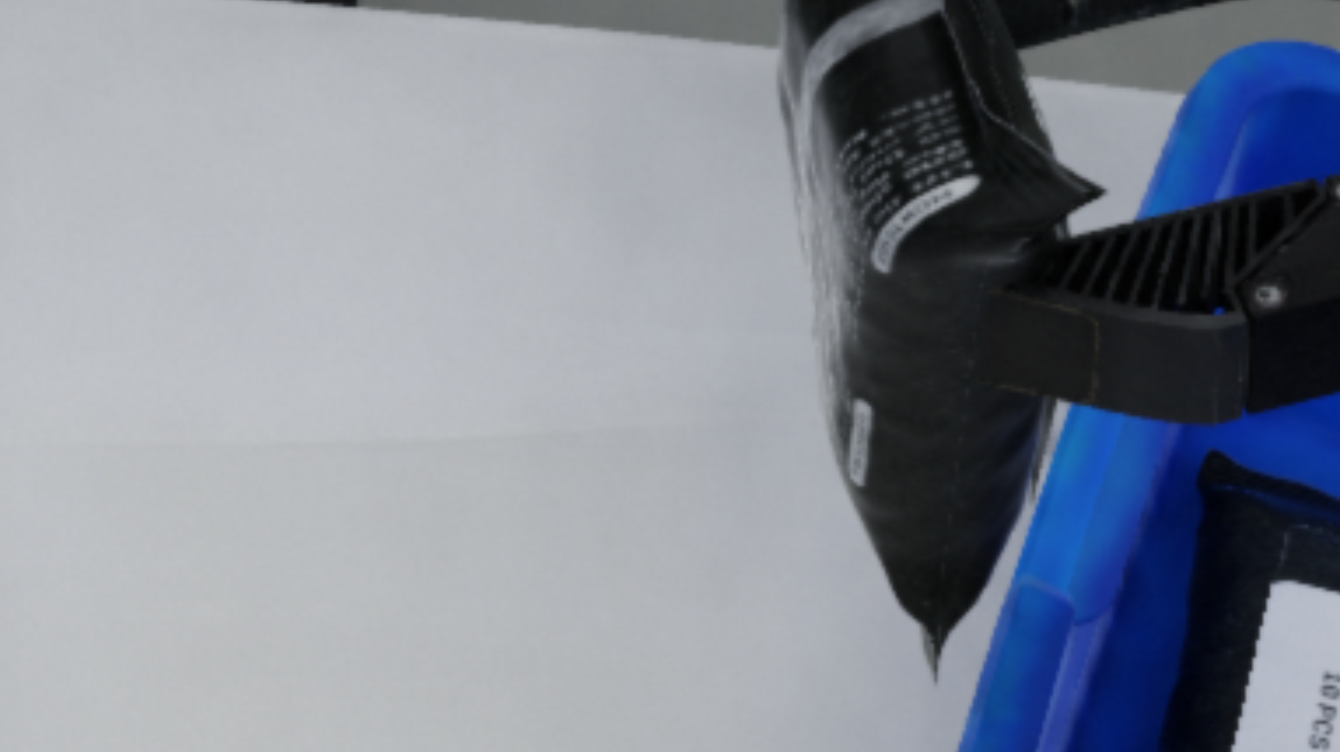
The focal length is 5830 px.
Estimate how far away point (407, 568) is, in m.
1.12
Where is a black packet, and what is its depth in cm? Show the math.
Position in the image: (876, 29)
Edges: (801, 260), (1066, 224)
Size in pixels = √((1066 − 801)² + (260 − 224)²) = 267 px
Physical size ≈ 4.6 cm
Distance = focal length × physical size / size in pixels = 5830 × 4.6 / 267 = 100.4 cm
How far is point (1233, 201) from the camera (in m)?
0.92
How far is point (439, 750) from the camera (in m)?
1.09
